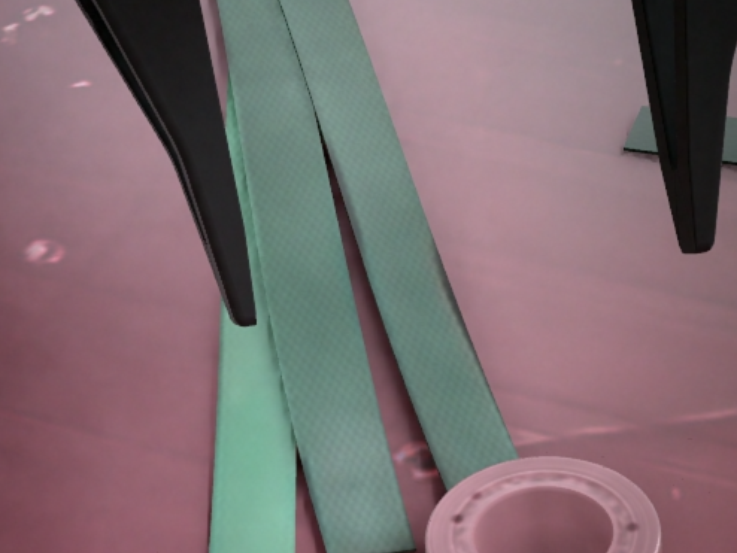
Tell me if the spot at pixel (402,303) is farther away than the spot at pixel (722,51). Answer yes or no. yes
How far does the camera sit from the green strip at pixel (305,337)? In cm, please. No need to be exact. about 67 cm
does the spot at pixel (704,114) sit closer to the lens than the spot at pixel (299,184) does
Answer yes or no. yes
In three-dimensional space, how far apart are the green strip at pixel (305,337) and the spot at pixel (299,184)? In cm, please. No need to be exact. about 5 cm
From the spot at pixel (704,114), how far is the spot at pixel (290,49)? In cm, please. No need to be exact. about 19 cm
